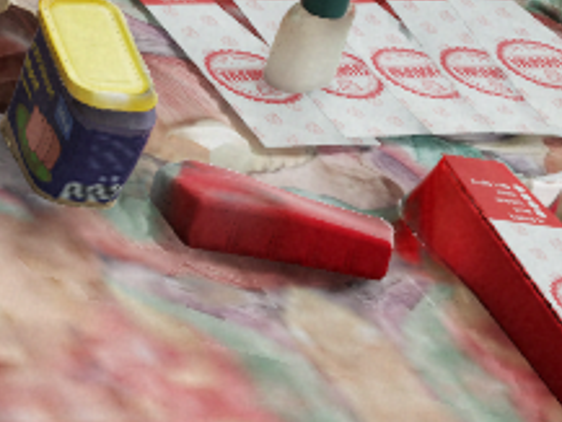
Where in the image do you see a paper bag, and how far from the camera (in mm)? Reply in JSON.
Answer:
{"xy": [283, 117], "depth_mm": 2843}

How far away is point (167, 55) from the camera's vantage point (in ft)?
9.46

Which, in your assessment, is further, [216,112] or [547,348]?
[216,112]

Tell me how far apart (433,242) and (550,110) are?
0.874ft

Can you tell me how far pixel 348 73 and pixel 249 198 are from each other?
0.30m

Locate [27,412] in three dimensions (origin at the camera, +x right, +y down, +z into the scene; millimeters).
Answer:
(-156, 124, 2424)

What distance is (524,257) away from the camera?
2687 millimetres

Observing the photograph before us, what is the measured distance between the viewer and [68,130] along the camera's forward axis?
263.1 centimetres

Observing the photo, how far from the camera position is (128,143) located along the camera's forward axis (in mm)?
2637

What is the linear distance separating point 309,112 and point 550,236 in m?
0.23

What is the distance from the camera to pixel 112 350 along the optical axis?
8.254 feet

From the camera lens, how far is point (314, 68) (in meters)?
2.88

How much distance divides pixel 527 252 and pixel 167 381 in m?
0.32

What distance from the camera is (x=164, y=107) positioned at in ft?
9.24

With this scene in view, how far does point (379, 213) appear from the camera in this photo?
278.5 centimetres

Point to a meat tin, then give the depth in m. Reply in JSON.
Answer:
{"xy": [110, 148], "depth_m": 2.636}

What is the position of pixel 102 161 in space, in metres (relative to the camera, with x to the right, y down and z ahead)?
(-0.120, -0.033, 2.642)
